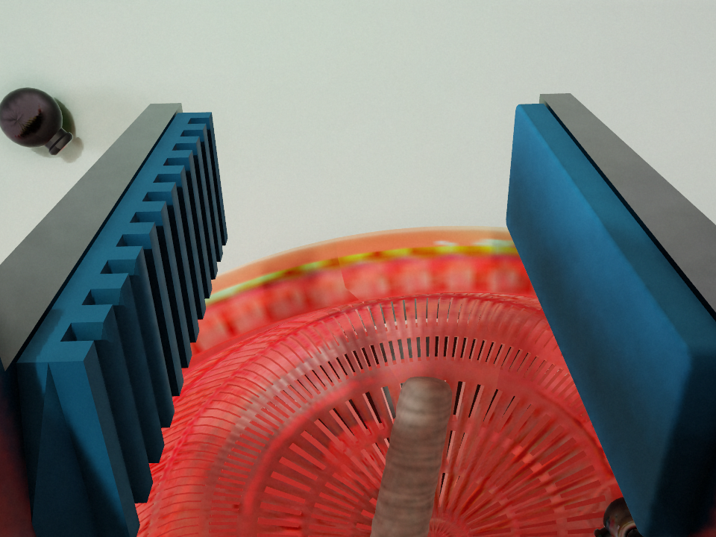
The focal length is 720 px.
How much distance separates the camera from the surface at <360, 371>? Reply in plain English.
The z-distance from the camera to the surface at <360, 371> is 224mm.

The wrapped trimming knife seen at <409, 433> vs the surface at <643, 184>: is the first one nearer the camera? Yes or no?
No.

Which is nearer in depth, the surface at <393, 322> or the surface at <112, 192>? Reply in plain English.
Of the surface at <112, 192> and the surface at <393, 322>, the one nearer the lens is the surface at <112, 192>.

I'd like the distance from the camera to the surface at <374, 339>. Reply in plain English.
The surface at <374, 339> lies at roughly 219mm from the camera.

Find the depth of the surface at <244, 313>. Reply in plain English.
From where the picture was taken, the surface at <244, 313> is about 136mm away.

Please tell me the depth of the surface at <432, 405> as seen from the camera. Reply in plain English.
From the viewpoint of this photo, the surface at <432, 405> is 213mm away.

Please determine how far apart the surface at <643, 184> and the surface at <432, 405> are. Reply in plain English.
In the real scene, the surface at <643, 184> and the surface at <432, 405> are separated by 160mm, point to point.

